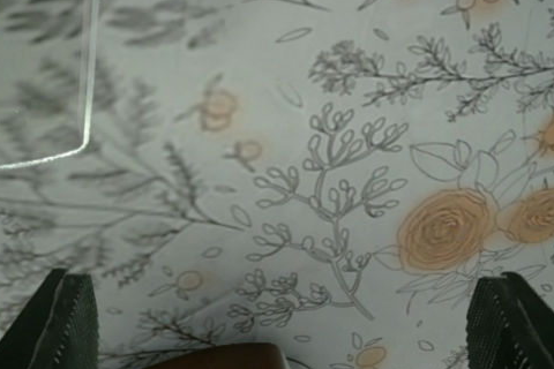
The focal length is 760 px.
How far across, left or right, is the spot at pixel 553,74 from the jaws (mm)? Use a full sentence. The left/right displacement of the spot at pixel 553,74 relative to the tool tip is 98 millimeters right.
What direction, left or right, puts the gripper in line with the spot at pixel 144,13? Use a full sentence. Horizontally, the spot at pixel 144,13 is offset from the gripper to the left.
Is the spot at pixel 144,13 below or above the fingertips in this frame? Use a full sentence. In the frame, the spot at pixel 144,13 is above the fingertips.
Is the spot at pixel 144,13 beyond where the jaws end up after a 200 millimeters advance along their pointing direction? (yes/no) no
